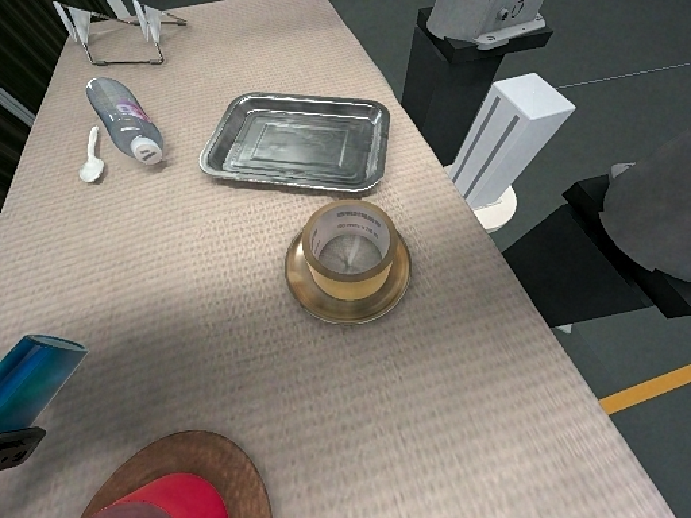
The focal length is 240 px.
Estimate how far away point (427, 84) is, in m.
0.524
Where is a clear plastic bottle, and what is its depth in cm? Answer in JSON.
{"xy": [128, 120], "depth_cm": 31.4}
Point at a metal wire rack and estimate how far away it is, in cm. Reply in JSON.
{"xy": [81, 18], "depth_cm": 49.4}
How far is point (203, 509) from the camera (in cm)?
16.8
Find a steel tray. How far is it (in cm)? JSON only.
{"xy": [356, 128], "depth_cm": 37.5}
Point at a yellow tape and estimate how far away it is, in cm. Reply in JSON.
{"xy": [362, 224], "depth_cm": 26.8}
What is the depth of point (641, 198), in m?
0.244
